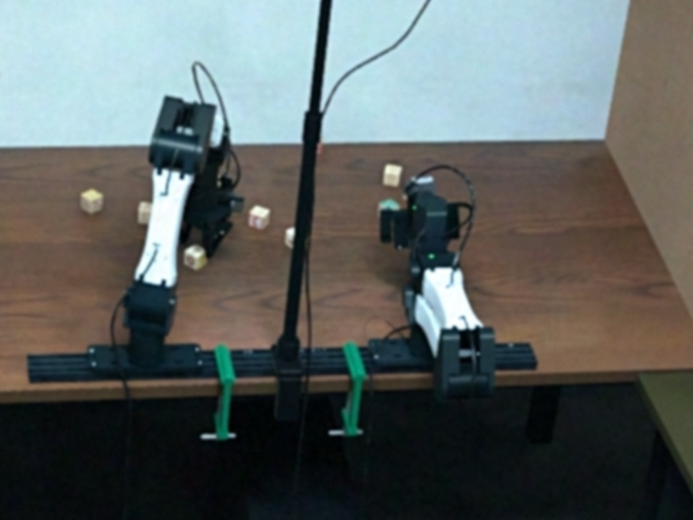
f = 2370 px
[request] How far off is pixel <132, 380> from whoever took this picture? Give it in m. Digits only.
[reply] 4.10
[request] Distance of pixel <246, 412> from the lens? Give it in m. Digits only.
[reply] 4.69
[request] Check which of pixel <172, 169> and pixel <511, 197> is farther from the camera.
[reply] pixel <511, 197>
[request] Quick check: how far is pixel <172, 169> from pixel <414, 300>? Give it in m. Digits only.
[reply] 0.49
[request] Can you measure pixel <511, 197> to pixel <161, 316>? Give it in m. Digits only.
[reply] 0.98
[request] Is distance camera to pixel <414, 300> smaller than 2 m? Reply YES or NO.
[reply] NO
